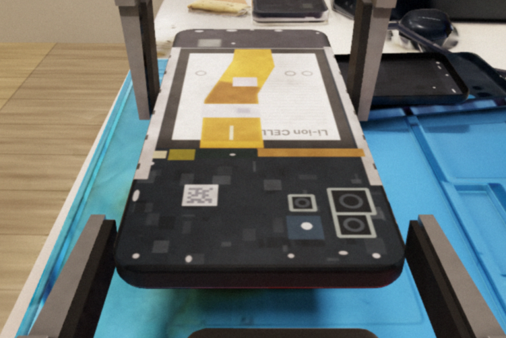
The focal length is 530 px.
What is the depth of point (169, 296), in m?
0.25
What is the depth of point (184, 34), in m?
0.26
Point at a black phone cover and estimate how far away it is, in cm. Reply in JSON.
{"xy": [425, 85], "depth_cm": 40.5}
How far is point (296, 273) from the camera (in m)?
0.13
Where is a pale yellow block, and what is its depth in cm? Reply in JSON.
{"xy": [211, 5], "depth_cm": 59.3}
